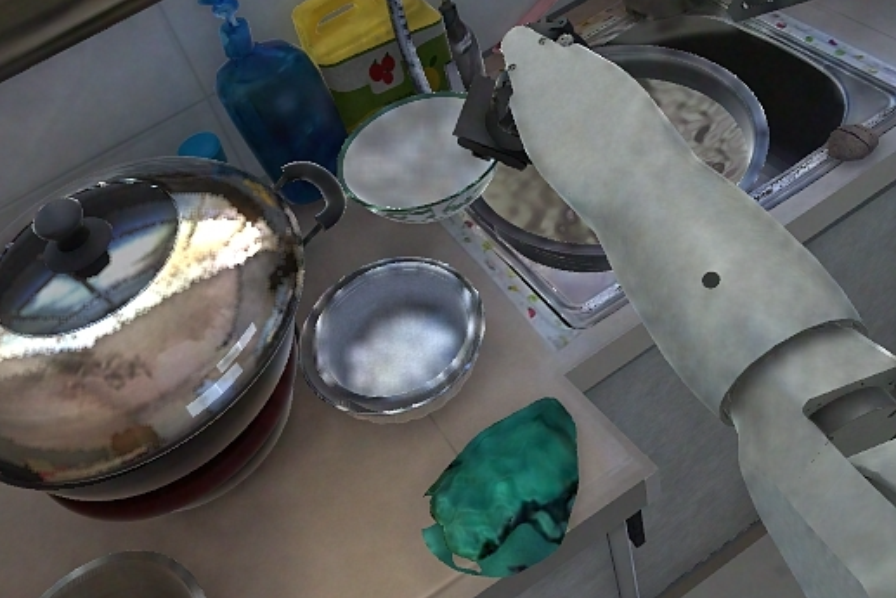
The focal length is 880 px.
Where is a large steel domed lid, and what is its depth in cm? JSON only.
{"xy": [196, 264], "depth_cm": 71.5}
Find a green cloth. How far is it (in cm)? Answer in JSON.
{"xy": [491, 505], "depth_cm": 74.3}
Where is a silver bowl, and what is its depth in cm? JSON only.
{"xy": [441, 399], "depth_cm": 79.3}
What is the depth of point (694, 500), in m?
1.20
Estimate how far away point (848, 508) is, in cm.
40.7
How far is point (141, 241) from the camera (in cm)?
73.1
